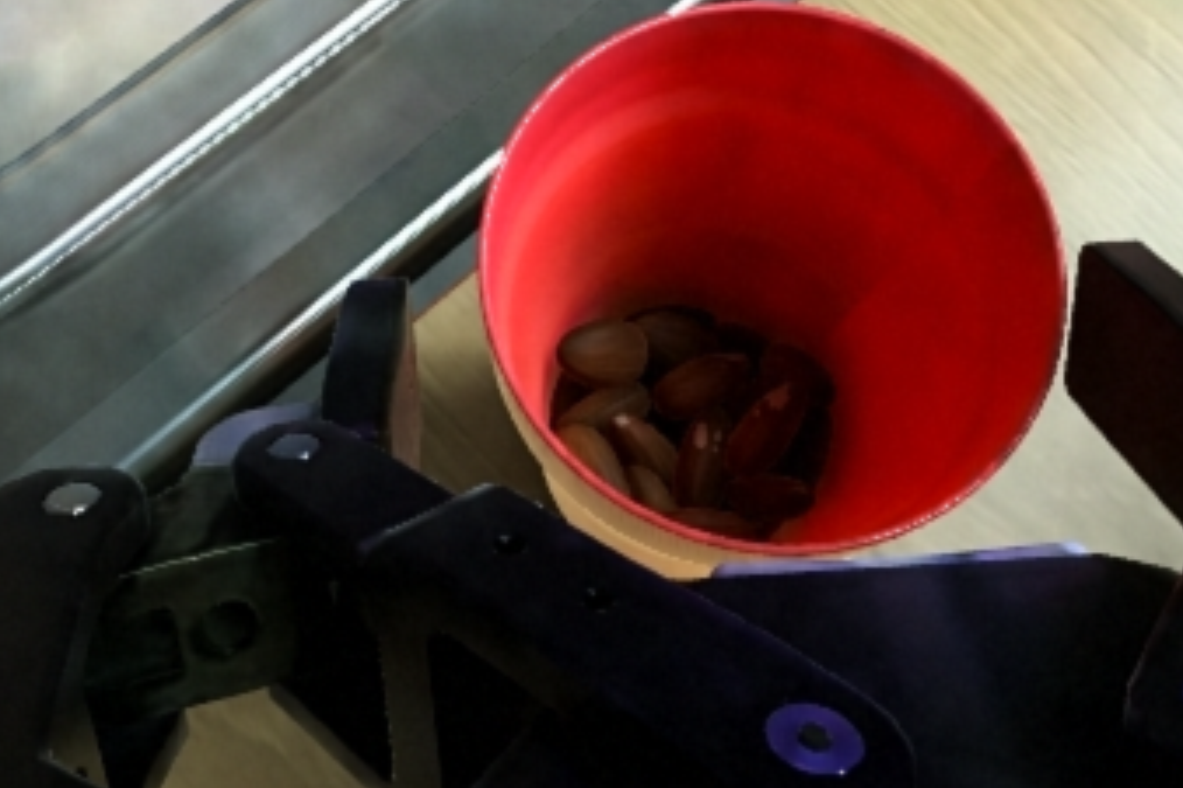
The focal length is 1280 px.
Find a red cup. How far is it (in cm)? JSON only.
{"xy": [649, 159], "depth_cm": 20.3}
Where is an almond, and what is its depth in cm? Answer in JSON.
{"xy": [614, 358], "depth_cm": 23.7}
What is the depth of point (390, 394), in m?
0.129
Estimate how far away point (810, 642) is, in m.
0.092
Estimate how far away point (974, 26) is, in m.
0.295
